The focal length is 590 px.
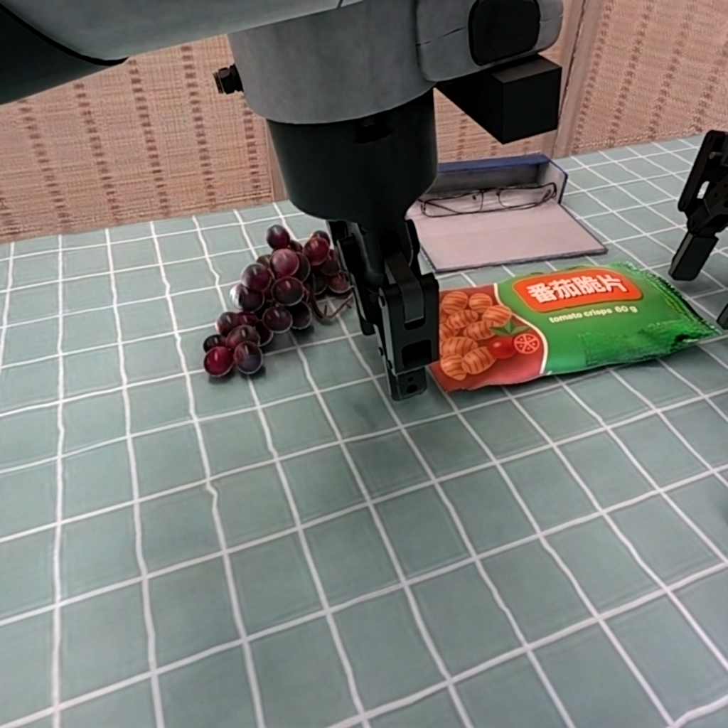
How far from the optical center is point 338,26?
0.657ft

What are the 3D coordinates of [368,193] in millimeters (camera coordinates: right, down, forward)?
(2, -73, 251)

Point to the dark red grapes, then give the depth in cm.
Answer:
[309,271], 43.9 cm

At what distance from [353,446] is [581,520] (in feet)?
0.425

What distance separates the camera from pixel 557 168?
1.839 ft

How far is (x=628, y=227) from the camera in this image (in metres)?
0.545

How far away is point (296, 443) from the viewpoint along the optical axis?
1.122 feet

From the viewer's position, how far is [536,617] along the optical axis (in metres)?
0.268

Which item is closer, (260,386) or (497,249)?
(260,386)

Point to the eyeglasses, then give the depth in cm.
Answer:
(429, 208), 54.7 cm

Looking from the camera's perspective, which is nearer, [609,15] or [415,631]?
[415,631]

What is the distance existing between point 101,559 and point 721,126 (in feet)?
3.307

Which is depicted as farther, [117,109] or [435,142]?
[117,109]

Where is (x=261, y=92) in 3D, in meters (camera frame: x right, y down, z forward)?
(-0.039, -0.105, 0.226)

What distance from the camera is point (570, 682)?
0.247 m

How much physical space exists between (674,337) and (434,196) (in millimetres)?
274

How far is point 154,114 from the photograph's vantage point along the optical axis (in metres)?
0.737

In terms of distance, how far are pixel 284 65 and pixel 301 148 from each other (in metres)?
0.036

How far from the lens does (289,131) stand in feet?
0.788
